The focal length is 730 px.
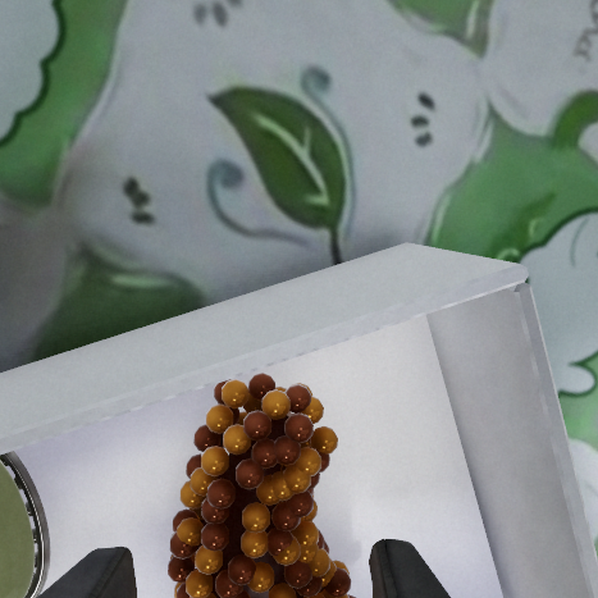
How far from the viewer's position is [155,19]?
0.10 m

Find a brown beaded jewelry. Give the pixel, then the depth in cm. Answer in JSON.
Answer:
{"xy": [250, 516], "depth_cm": 9.7}

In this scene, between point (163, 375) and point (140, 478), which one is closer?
point (163, 375)

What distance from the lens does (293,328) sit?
0.236 feet

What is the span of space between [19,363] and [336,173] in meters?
0.06

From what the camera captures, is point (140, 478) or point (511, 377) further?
point (140, 478)

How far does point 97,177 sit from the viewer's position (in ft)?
0.35

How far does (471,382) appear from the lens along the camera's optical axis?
0.313 feet

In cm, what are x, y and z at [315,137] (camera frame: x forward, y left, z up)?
(11.0, -0.3, 2.5)

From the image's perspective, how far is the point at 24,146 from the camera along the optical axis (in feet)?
0.35

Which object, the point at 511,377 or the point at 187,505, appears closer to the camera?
the point at 511,377

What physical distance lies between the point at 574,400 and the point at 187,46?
0.277ft

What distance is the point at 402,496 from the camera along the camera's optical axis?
0.375 ft

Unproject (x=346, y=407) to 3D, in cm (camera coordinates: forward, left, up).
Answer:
(11.1, -0.7, -1.6)

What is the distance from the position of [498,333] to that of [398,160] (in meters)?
0.04

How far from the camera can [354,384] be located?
11.0 cm

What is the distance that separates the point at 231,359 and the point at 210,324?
2.5 cm

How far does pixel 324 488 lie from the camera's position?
4.43 inches
